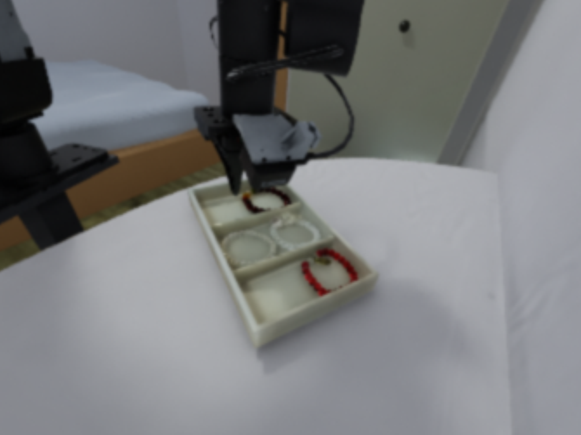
Checking: how far is the red bead bracelet located at column 318, row 286 from my camera right now? [inches] Reply in plain English. 10.4 inches from the camera.
Checking: how far is the beige bracelet tray located at column 266, row 300 from my camera right now? [inches] Reply in plain English. 10.1 inches from the camera.
Checking: how far is the clear bead bracelet located at column 295, row 217 from my camera right now? [inches] Reply in plain English. 14.1 inches from the camera.
Checking: how far is the surface at column 37, row 212 from my camera right now? [inches] Reply in plain English. 14.5 inches from the camera.
Checking: how far is the surface at column 28, row 127 from my camera right now? [inches] Reply in plain English. 13.3 inches from the camera.
Checking: how far is the surface at column 349, row 33 from my camera right now? [inches] Reply in plain English. 8.8 inches from the camera.
Of the surface at column 325, row 68 and the surface at column 47, row 245, which has the smaller depth? Reply in plain English. The surface at column 325, row 68 is closer.
